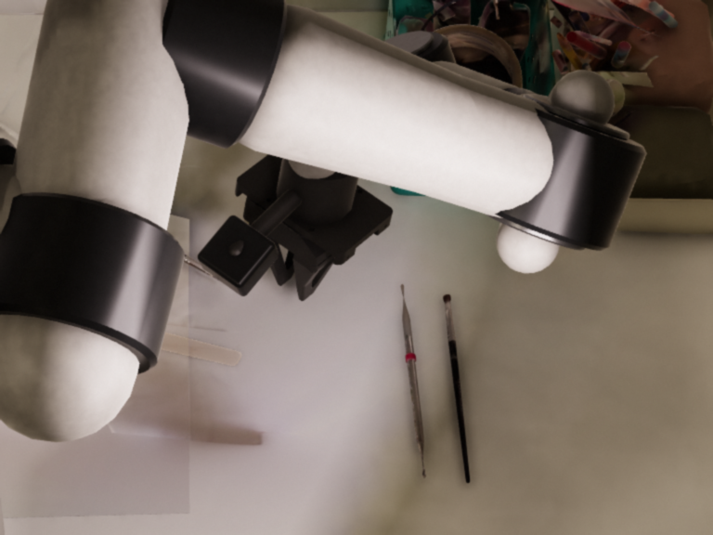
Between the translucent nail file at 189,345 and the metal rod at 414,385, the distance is 18 cm.
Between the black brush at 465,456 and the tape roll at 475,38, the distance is 36 cm.
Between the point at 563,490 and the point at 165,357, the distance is 32 cm.
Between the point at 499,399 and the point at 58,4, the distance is 70 cm.
